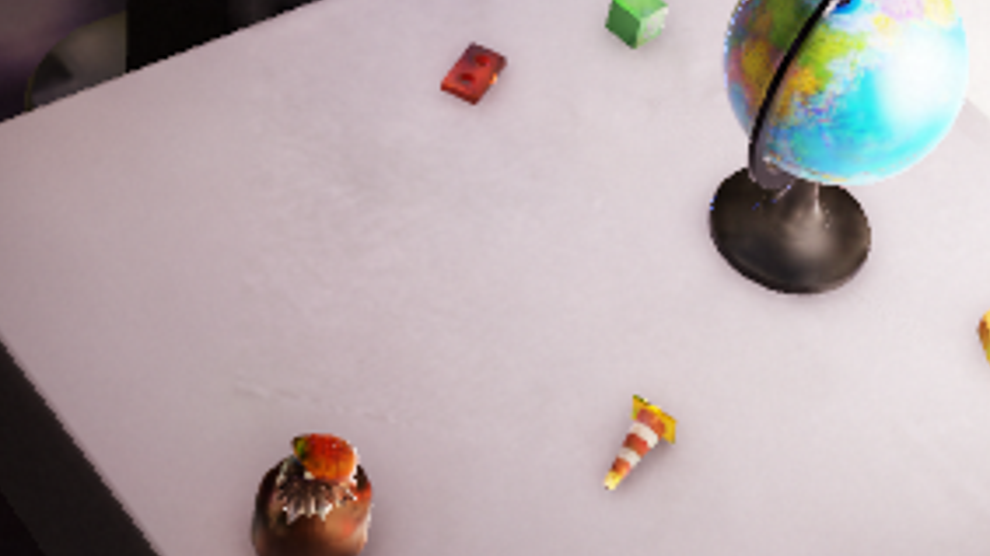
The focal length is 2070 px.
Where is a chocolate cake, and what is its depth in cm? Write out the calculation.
Location: (309, 512)
Opposite edges: (255, 498), (370, 517)
Span in the image = sqrt((370 - 255)**2 + (517 - 498)**2) = 117 px
True span ~ 5.6 cm
Depth = focal length * true span / span in the image = 2070 * 5.6 / 117 = 99.1 cm
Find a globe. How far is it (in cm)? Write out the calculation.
Location: (834, 106)
Opposite edges: (731, 108), (951, 127)
Span in the image = sqrt((951 - 731)**2 + (127 - 108)**2) = 221 px
True span ~ 12.2 cm
Depth = focal length * true span / span in the image = 2070 * 12.2 / 221 = 114.3 cm
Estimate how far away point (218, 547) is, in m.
1.02
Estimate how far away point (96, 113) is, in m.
1.21
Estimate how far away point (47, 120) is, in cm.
119.7
